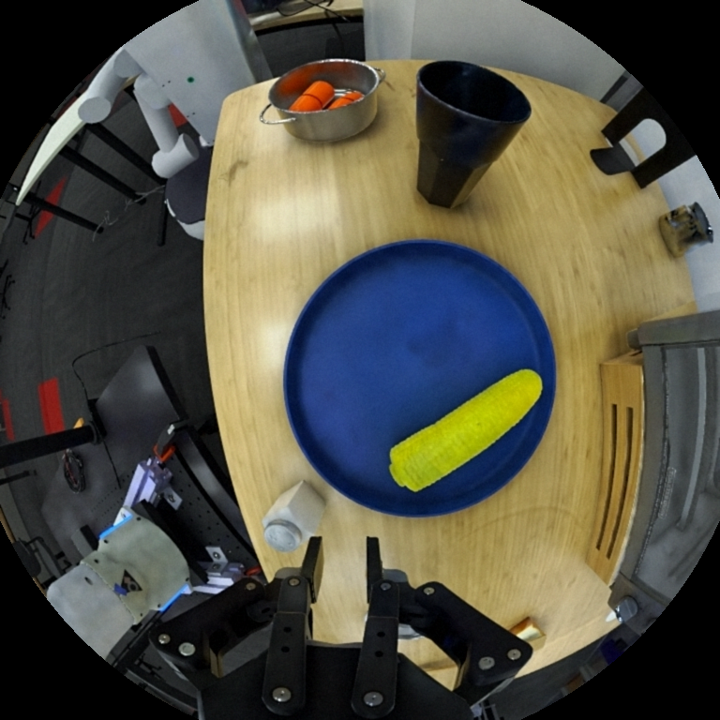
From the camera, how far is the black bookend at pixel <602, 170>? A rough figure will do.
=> ~21 centimetres.
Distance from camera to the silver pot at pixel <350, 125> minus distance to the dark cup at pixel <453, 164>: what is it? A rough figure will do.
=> ~5 centimetres.
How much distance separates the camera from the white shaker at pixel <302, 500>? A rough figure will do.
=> ~21 centimetres.
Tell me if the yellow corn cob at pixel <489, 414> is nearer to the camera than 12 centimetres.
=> No.
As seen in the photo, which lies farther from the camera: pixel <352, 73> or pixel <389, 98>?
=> Pixel <389, 98>.
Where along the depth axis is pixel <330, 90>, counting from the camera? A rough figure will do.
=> ~21 centimetres.
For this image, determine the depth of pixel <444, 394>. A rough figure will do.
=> ~23 centimetres.
